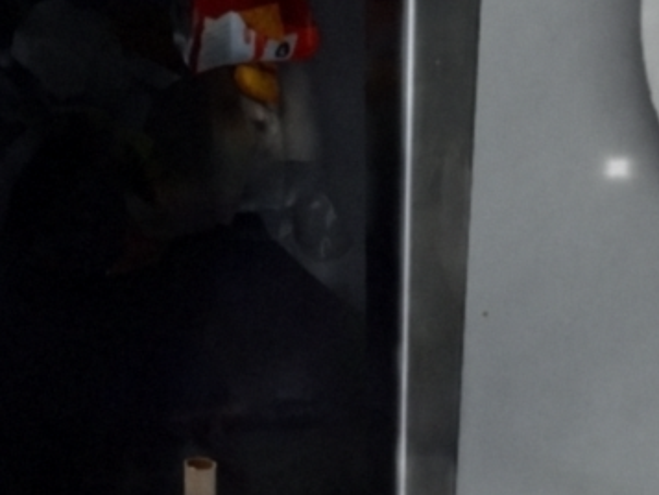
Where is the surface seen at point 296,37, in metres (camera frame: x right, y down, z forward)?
(-0.026, -0.146, 0.455)

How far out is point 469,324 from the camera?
8.07 inches

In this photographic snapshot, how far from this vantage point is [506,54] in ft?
0.581

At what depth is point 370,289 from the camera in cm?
24.3

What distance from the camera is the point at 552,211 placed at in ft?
0.641

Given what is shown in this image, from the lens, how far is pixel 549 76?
0.181m

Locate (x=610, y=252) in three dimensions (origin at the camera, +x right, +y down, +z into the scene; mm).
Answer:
(75, 1, 202)

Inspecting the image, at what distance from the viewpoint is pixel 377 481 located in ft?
0.847

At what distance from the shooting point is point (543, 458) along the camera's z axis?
227mm

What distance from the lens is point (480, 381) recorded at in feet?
0.699

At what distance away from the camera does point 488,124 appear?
18.3 centimetres

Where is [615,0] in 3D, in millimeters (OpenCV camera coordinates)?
(68, -61, 176)
